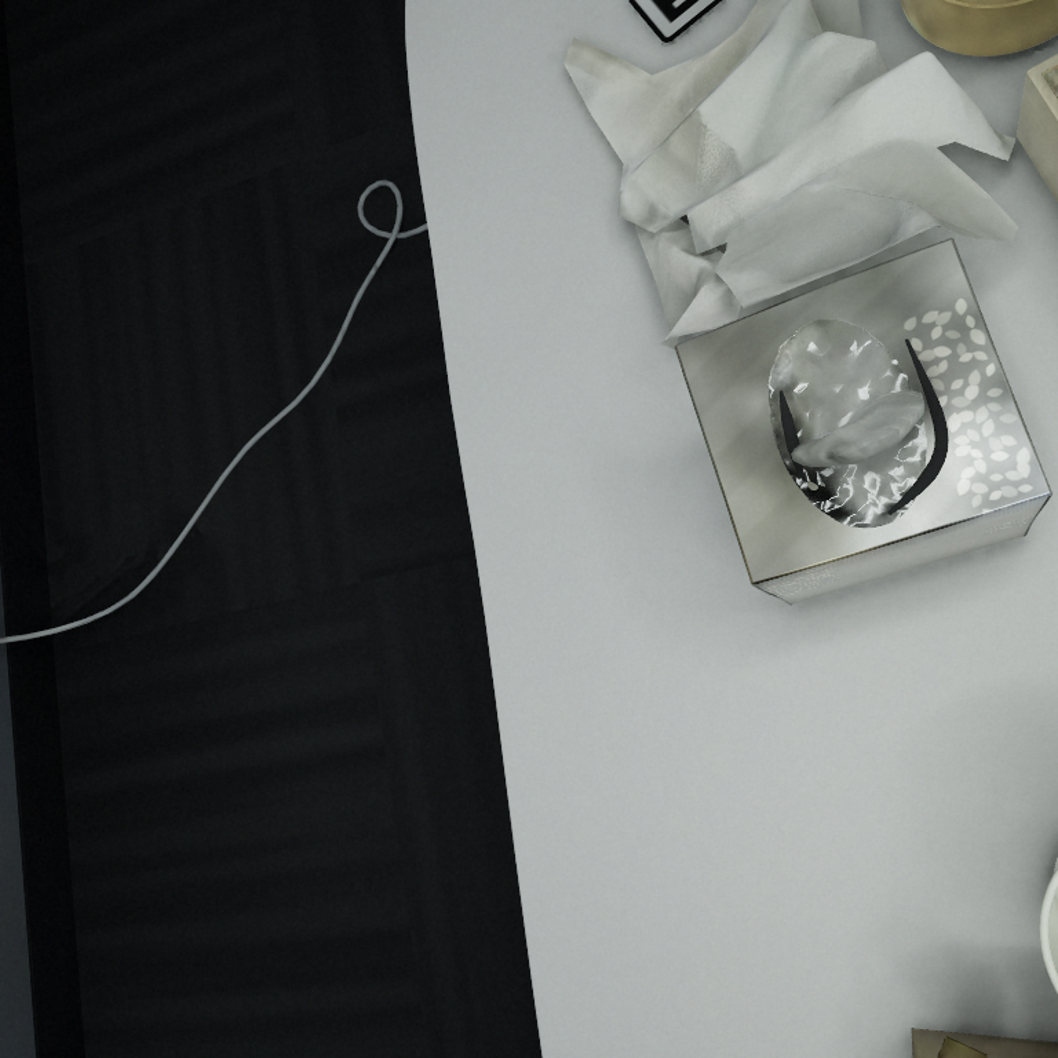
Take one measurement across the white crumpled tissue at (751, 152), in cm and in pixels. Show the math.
Actual size ≈ 17.1 cm
Edge pixels: (620, 194), (960, 86)
Size in the image = sqrt((960 - 620)^2 + (194 - 86)^2) = 357 px
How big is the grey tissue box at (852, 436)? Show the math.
Actual size ≈ 11.3 cm
Edge pixels: (719, 486), (1008, 379)
Size in the image = sqrt((1008 - 719)^2 + (486 - 379)^2) = 308 px
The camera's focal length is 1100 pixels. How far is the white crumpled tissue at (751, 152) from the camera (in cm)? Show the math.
Depth = focal length * actual size / size in the image = 1100 * 17.1 / 357 = 52.7 cm
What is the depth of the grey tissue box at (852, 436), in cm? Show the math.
Depth = focal length * actual size / size in the image = 1100 * 11.3 / 308 = 40.4 cm
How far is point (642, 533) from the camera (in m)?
0.590
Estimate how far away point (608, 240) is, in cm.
61.8
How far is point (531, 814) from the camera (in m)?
0.594
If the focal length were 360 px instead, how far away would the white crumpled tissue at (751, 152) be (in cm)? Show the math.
Depth = focal length * actual size / size in the image = 360 * 17.1 / 357 = 17.2 cm
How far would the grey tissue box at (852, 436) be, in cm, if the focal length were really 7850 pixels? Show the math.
Depth = focal length * actual size / size in the image = 7850 * 11.3 / 308 = 288.0 cm
